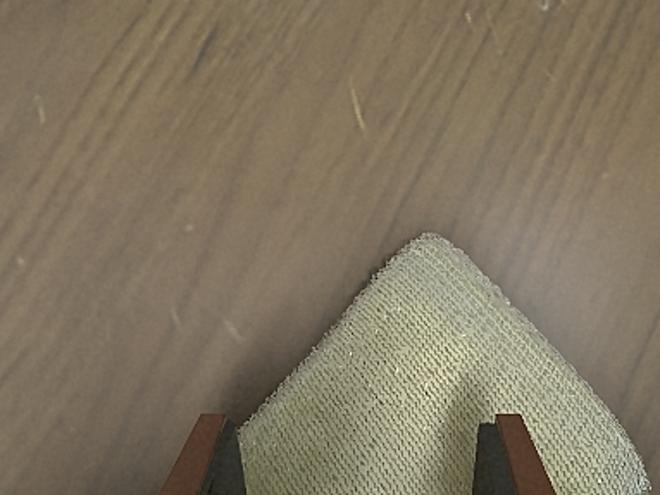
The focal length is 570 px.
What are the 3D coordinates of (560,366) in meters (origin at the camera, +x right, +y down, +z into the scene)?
(0.052, 0.026, 0.124)

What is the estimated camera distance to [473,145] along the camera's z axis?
155mm

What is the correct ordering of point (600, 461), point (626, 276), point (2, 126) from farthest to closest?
point (2, 126), point (626, 276), point (600, 461)

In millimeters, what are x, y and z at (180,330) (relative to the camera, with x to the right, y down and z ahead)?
(-38, 21, 153)

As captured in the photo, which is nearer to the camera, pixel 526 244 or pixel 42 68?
pixel 526 244

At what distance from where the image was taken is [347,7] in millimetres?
165

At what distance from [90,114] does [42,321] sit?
0.058 m

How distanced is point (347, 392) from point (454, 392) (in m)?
0.023

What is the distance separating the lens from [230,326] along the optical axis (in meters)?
0.152

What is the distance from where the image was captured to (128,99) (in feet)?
0.543

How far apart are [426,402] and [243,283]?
2.32 inches

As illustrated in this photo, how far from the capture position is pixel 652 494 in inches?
5.34

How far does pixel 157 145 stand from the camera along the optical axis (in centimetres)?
16.2

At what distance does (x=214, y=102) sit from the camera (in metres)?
0.163

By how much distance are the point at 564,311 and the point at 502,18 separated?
3.35 inches

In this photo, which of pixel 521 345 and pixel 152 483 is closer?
pixel 521 345

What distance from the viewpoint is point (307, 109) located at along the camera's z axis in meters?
0.161

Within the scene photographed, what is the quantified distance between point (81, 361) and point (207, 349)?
0.106 feet

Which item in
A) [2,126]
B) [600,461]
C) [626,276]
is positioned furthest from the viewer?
[2,126]

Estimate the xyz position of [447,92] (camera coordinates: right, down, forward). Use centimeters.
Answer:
(3.3, -4.4, 15.8)

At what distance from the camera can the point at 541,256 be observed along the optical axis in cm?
14.8
